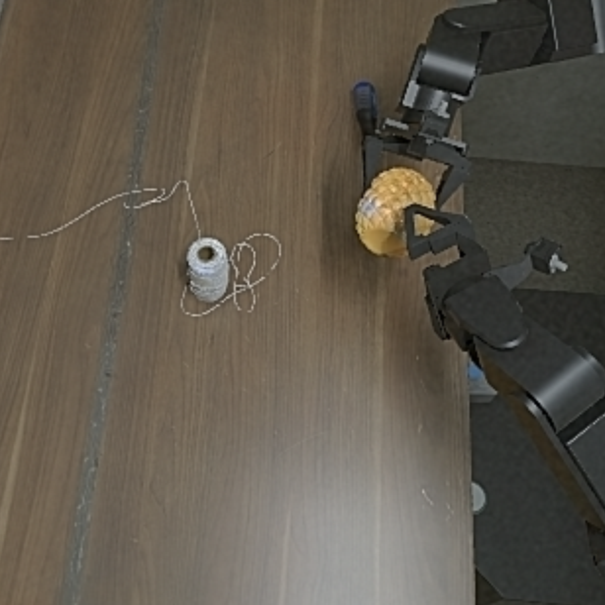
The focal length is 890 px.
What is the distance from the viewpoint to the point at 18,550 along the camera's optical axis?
106.3 centimetres

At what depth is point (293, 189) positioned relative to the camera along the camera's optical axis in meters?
1.277

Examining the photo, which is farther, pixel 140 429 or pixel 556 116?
pixel 556 116

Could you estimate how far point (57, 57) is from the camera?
4.404 ft

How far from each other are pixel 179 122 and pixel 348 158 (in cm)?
25.8

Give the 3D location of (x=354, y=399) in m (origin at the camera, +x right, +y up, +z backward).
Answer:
(0.063, -0.121, -1.165)

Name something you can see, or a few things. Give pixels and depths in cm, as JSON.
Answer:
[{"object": "white string spool", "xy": [207, 272], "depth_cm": 111.2}]

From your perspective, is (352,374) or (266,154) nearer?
(352,374)

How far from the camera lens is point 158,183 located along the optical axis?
1.267 m

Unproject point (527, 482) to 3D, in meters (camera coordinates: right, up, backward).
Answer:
(0.413, -0.329, -1.773)

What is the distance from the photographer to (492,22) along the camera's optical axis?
1054 mm

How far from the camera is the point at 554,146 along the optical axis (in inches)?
89.54

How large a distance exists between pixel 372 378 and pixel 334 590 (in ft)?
0.854

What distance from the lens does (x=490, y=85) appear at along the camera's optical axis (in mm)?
2066

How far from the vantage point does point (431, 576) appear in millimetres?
1092

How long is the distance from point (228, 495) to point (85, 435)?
0.195 meters

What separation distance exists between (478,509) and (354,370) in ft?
1.996
